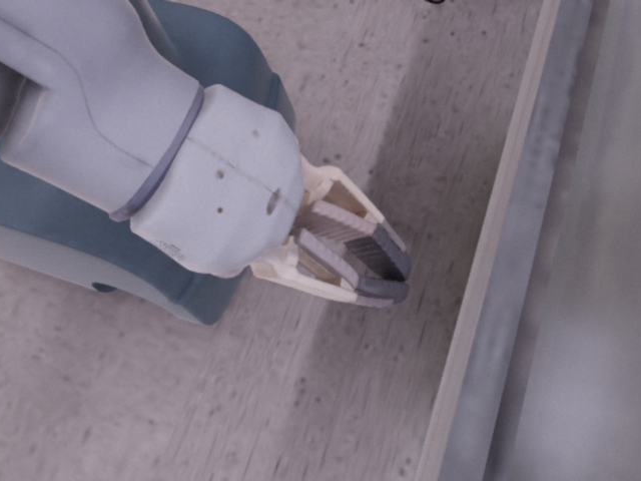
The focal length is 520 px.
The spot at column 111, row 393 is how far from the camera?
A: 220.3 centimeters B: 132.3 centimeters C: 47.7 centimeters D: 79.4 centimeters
D
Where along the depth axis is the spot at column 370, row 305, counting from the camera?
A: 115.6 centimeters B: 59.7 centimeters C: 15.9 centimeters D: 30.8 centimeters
D
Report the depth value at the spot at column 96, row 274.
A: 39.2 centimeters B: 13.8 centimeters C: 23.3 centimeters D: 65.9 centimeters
D
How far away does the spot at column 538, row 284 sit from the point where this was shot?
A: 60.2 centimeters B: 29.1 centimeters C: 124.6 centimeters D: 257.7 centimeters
B
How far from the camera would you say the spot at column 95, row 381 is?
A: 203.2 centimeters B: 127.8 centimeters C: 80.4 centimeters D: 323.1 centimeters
C
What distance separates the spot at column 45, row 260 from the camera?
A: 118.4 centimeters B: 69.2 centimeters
B
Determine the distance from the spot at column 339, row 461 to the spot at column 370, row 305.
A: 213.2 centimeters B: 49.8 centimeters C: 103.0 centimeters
B
